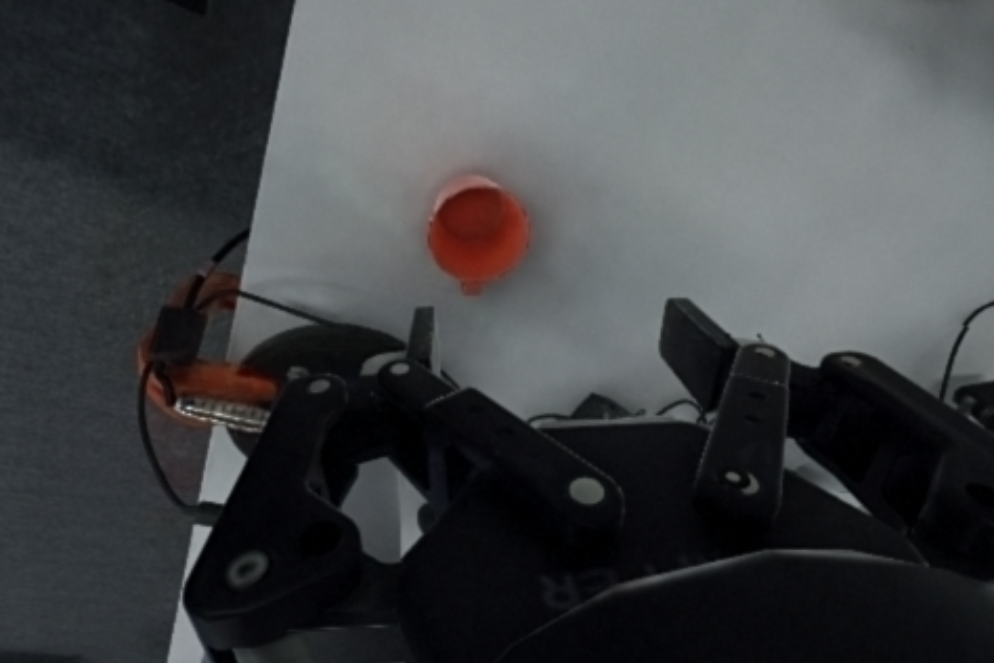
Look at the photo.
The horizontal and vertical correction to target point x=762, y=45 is 148 mm to the right and 95 mm up.
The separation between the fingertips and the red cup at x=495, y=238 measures 146 mm.
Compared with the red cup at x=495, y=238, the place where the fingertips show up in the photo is lower.
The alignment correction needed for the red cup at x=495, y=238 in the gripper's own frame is 5 mm to the left and 12 mm down.
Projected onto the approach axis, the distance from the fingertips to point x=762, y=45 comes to 152 mm.
